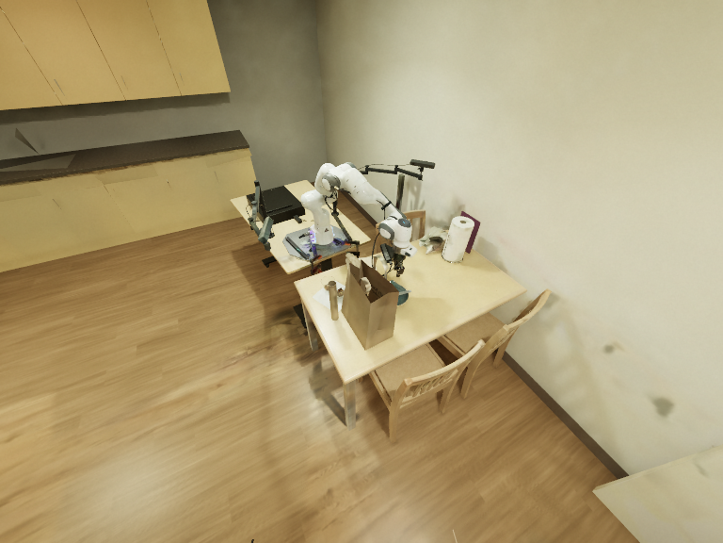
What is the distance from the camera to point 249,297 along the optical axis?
2715 mm

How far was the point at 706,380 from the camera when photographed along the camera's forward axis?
1.185 meters

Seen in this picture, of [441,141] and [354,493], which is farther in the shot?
[441,141]

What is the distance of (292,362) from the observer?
2.217 meters

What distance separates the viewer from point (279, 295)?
2737mm

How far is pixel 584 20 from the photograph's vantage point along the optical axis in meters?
1.181

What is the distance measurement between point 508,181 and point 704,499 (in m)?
1.691

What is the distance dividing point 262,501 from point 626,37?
9.190ft

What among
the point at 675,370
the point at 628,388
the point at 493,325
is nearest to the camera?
the point at 675,370

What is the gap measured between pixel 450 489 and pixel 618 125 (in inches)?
80.66

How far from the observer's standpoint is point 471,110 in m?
1.807

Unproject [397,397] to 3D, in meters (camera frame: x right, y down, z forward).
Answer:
(0.180, 0.624, 1.373)

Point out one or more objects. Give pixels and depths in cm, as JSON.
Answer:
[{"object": "white paper towel roll", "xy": [461, 238], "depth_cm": 180.6}, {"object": "wooden chair", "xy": [417, 374], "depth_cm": 169.4}, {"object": "brown paper shopping bag", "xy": [373, 324], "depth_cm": 134.3}]

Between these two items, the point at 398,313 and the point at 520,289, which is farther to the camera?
the point at 520,289

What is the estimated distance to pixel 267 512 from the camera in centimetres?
155.2

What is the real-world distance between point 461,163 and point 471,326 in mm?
1178

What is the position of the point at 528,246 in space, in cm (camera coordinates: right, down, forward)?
(105.1, -15.7, 173.9)

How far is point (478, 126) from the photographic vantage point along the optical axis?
1.794 meters
